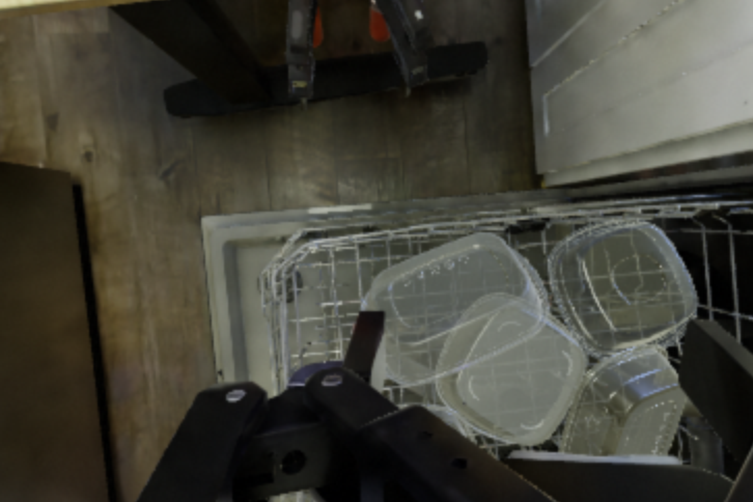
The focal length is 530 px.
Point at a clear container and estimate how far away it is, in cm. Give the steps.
Pixel: (534, 374)
Opposite edges: (500, 354), (548, 437)
Apparent size = sqrt((548 - 500)^2 + (437 - 354)^2) = 96 px
Real size ≈ 10.9 cm
Distance from the camera = focal length * real size / apparent size = 530 * 10.9 / 96 = 60.2 cm
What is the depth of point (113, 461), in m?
1.169
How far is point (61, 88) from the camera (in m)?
1.137
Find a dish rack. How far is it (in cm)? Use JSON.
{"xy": [687, 212], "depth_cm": 58.2}
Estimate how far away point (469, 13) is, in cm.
122.3
